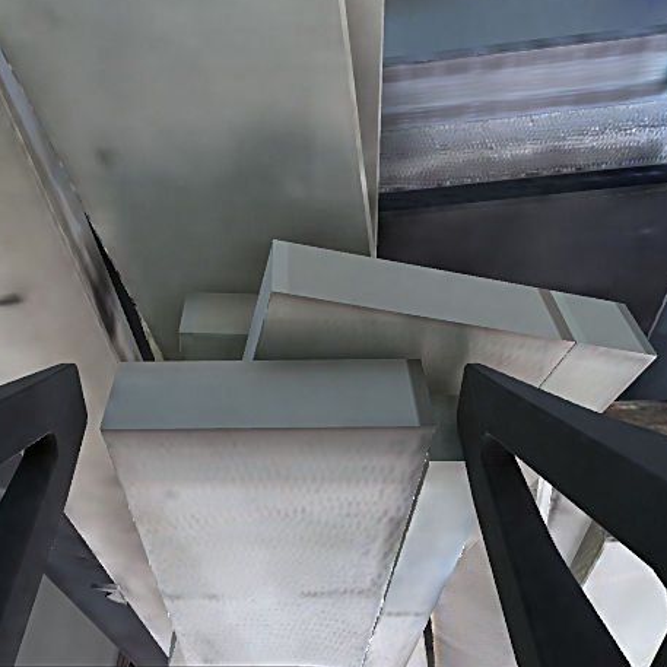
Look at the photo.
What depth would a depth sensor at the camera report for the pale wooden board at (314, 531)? 13.3 centimetres from the camera.
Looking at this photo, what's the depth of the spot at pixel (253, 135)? The camera is 11.3 centimetres from the spot at pixel (253, 135).
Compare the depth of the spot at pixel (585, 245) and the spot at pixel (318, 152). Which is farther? The spot at pixel (585, 245) is farther.
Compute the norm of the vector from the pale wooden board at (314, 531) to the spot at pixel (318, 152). 8.5 centimetres or so.
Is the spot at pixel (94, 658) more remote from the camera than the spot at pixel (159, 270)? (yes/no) yes
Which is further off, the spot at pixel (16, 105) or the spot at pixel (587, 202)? The spot at pixel (587, 202) is more distant.
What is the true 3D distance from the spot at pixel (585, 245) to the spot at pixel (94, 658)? Straight line: 136.4 centimetres.
